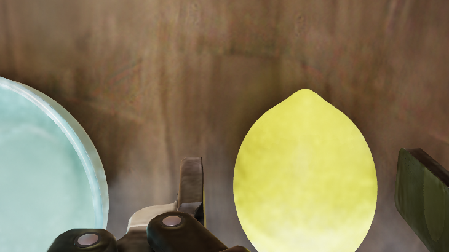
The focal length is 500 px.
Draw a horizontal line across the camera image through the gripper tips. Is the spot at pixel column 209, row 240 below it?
Yes.
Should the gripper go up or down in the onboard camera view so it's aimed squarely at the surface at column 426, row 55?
Up.
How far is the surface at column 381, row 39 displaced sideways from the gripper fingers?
Right by 3.2 cm.
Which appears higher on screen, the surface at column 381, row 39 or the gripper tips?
The surface at column 381, row 39.
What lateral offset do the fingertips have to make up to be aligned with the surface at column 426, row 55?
Right by 4.9 cm.
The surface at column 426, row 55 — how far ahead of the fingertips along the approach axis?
About 2.1 cm.
